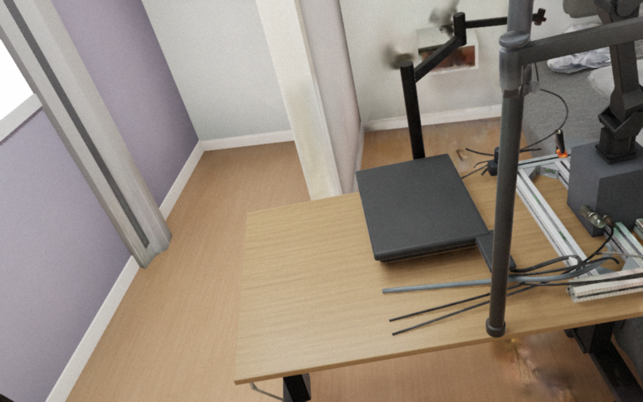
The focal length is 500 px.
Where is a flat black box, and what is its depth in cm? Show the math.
Position in the image: (417, 227)
Opposite edges: (368, 232), (479, 211)
Size in pixels = sqrt((479 - 368)**2 + (232 - 211)**2) = 113 px
Actual size ~ 28.8 cm
Distance from the camera = focal length * actual size / size in pixels = 500 * 28.8 / 113 = 127.4 cm
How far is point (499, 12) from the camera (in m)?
2.81
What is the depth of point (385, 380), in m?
1.90
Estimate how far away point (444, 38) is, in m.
2.74
